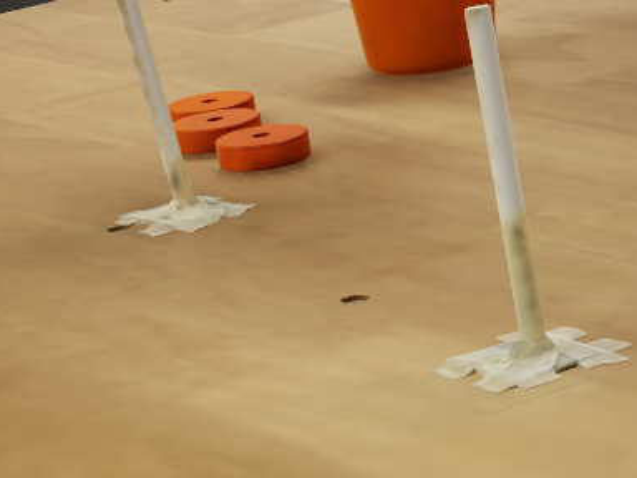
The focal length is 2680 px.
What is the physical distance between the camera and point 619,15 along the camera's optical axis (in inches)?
48.59

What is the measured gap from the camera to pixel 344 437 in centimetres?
71.1

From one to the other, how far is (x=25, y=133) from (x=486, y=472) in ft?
1.75

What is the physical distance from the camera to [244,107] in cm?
111.2

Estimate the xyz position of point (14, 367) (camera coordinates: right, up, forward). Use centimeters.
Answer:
(-9.3, -3.9, 81.8)

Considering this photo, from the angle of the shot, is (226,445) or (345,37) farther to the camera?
(345,37)

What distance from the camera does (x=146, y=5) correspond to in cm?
145.9

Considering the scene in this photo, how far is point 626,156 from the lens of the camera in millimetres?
969

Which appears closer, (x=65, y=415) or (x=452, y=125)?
(x=65, y=415)

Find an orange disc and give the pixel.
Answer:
(296, 146)

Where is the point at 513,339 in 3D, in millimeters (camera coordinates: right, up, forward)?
(56, -29, 773)

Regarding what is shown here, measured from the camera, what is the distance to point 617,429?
2.253 ft

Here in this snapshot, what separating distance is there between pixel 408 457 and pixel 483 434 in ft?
0.07

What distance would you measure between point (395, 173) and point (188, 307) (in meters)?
0.16

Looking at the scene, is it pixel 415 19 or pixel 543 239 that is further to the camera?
pixel 415 19

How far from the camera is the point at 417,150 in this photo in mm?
1027

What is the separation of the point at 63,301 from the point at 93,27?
0.55 metres

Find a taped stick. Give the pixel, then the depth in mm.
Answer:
(183, 206), 973 mm

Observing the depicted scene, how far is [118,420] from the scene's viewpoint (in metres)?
0.75
